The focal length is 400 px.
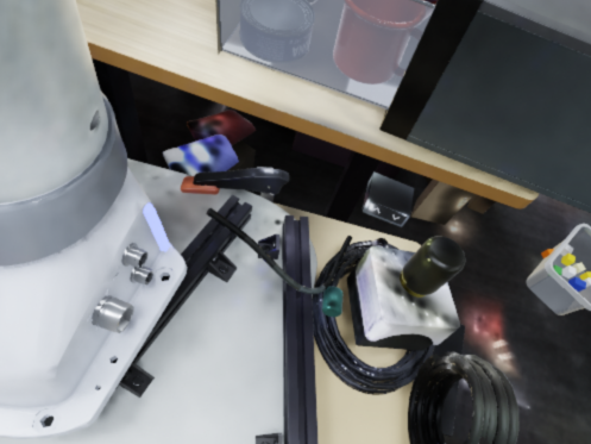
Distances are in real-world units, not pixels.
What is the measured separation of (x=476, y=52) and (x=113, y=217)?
0.336m

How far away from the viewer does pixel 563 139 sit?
0.406 m

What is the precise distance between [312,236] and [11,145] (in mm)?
310

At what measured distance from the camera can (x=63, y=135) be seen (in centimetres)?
20.7

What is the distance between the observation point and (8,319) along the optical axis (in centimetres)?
23.3

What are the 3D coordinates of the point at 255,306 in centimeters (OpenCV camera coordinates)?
(-3.8, 8.9, 38.7)

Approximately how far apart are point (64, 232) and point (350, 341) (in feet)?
0.894

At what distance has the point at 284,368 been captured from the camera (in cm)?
34.8

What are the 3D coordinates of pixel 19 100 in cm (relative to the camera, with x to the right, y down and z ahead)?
(-11.2, -4.7, 17.7)

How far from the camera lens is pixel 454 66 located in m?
0.390

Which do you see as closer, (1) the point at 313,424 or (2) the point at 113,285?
(2) the point at 113,285

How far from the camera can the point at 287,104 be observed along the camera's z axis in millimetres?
472

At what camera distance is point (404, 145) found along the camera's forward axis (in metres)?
0.473

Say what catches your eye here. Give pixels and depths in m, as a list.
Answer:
- emergency stop button box (416,292): 0.316 m

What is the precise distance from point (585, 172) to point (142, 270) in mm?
454

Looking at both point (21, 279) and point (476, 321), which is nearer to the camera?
point (21, 279)

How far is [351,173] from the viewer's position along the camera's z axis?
3.087ft
